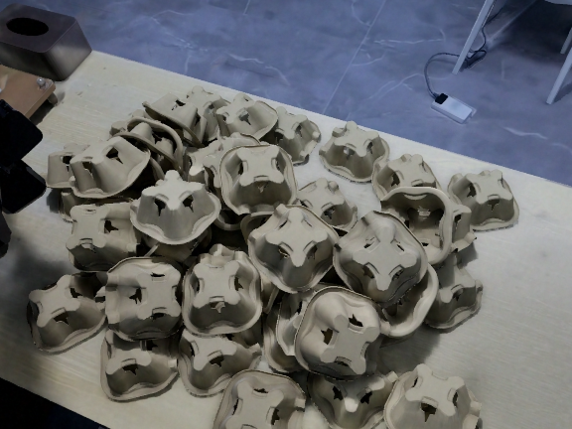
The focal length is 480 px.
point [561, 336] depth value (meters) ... 0.656
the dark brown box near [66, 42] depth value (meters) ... 0.963
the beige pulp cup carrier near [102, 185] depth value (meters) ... 0.700
